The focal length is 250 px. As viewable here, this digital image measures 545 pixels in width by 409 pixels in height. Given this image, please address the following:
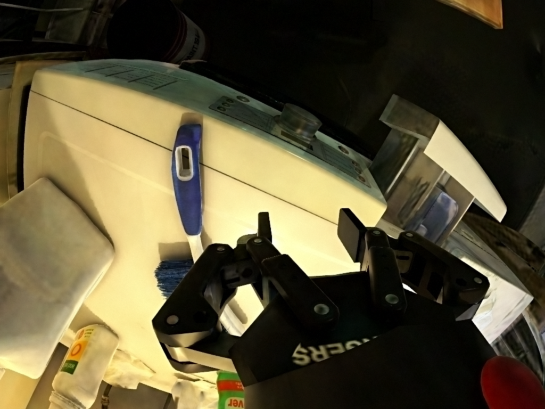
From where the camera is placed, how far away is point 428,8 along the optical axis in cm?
88.5

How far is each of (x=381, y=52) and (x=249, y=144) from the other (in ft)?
4.004

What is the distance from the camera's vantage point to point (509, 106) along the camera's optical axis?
3.581ft

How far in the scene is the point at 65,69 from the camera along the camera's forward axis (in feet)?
0.634

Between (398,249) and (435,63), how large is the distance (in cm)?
147.7

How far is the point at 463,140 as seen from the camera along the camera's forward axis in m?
1.220

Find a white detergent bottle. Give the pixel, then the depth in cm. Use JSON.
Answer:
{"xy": [89, 350], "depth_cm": 31.0}

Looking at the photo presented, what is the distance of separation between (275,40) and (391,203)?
1.020 metres

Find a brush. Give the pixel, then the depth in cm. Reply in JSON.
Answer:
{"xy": [189, 135], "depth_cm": 20.9}

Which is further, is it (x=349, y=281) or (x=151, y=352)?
(x=151, y=352)

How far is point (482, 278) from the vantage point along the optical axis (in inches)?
3.15

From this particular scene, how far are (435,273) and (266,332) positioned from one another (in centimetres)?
9.1

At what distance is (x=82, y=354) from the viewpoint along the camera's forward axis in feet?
0.976

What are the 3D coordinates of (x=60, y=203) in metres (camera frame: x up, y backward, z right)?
(0.001, -0.232, -0.262)

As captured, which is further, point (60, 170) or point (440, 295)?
point (60, 170)

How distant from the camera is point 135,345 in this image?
1.291 feet

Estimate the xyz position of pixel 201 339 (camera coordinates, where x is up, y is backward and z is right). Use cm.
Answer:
(-4.4, -7.2, -2.3)

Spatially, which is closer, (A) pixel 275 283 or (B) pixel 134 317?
(A) pixel 275 283

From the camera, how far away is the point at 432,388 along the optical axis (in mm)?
27
